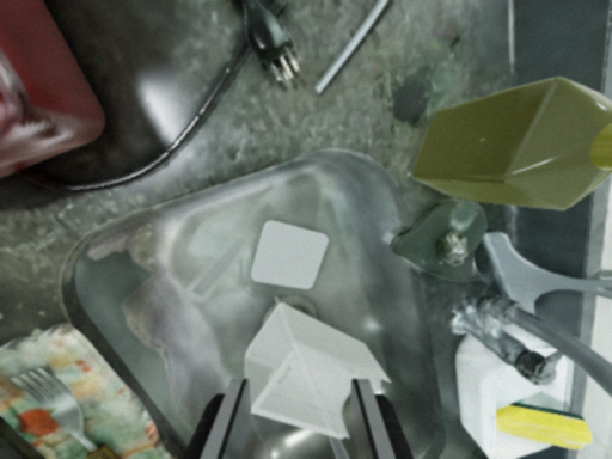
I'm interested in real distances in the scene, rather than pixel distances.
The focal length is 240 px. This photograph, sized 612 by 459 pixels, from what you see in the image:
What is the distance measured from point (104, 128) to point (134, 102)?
0.092 feet

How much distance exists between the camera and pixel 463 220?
0.260m

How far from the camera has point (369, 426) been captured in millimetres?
81

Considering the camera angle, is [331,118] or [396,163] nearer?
[331,118]

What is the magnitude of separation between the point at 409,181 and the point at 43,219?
12.01 inches

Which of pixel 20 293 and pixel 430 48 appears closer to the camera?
pixel 20 293

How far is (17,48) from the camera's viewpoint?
0.340 feet

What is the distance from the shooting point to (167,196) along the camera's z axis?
0.629 feet

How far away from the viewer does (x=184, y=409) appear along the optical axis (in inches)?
11.76

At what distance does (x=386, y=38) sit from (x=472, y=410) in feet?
1.494

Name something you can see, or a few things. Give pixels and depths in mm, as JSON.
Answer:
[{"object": "black power cord", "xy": [270, 42], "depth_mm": 163}, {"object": "patterned dish cloth", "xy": [106, 405], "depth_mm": 215}, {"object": "grey utensil", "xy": [513, 269], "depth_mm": 284}, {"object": "olive green bottle", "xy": [512, 144], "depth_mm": 157}, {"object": "grey tap", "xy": [485, 330], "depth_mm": 269}]

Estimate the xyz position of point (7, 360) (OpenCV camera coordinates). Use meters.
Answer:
(-0.230, 0.101, 0.186)

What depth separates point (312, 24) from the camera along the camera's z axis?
0.187 m

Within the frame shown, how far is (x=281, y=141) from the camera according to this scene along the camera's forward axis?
0.203 metres

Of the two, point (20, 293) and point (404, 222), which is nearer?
point (20, 293)

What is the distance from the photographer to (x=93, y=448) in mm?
217

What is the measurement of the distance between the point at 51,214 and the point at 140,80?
116mm

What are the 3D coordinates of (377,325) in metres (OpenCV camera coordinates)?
(0.132, 0.179, 0.449)
